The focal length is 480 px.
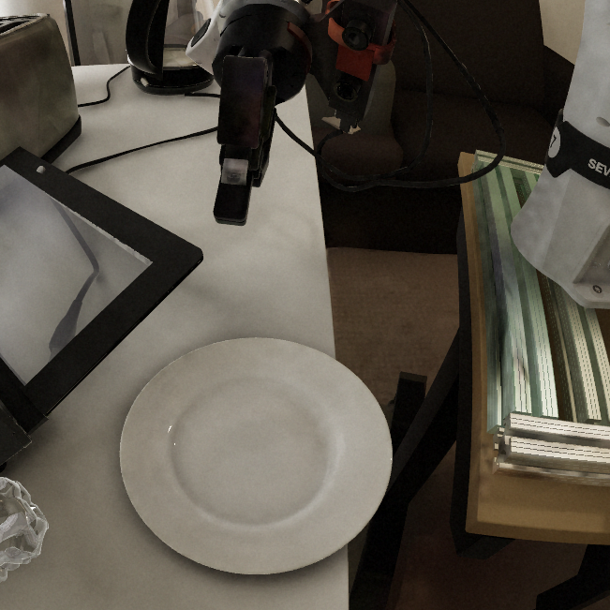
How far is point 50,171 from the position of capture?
398 mm

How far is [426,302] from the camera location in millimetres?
1507

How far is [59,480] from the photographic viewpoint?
266 mm

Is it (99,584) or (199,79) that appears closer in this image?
(99,584)

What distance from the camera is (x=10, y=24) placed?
0.457 meters

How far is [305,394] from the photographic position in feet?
1.086

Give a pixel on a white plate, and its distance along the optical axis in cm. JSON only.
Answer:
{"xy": [239, 417], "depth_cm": 31.4}

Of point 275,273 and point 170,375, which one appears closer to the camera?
point 170,375

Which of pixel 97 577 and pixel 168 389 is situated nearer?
pixel 97 577

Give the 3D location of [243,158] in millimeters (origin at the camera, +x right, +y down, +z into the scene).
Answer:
(-39, -94, 298)

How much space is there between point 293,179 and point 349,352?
2.797ft

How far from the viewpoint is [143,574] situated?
0.770 feet

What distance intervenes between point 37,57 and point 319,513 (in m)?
0.554

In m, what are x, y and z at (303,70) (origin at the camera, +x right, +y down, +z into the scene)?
(0.002, -0.175, 0.330)

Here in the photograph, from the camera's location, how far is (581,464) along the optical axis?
318 mm

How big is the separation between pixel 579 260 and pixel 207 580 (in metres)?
0.398

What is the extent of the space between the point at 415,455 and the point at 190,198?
524 mm

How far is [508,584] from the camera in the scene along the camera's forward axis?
0.894 metres
